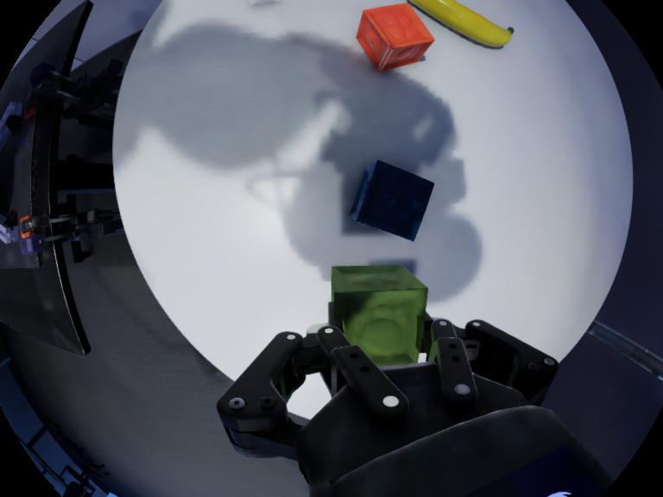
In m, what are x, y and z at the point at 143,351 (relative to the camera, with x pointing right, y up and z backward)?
(-1.088, -0.598, -1.097)

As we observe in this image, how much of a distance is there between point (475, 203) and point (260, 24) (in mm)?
332

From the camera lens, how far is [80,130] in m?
0.822

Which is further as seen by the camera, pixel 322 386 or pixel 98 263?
pixel 98 263

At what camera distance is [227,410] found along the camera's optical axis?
65 mm

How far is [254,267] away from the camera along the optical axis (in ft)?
0.864

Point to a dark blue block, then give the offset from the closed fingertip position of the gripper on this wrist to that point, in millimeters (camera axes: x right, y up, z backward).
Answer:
(380, 200), offset (13, 83, -35)

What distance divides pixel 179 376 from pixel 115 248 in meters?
0.792

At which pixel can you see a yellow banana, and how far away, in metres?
[480,33], 0.190 metres

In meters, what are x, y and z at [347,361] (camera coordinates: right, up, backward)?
(0.006, -0.042, -0.087)

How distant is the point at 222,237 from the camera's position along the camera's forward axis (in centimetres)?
25.5

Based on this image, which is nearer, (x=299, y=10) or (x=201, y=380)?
(x=299, y=10)

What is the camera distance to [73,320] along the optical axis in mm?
220

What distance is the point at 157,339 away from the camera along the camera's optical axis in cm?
108.2

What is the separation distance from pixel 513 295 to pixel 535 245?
0.078 m

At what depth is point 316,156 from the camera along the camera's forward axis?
24.3 centimetres

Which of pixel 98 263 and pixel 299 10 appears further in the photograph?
pixel 98 263

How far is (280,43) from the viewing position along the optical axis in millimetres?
214

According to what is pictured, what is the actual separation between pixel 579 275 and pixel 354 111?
0.463 metres

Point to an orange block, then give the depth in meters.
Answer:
(399, 35), 0.172 meters
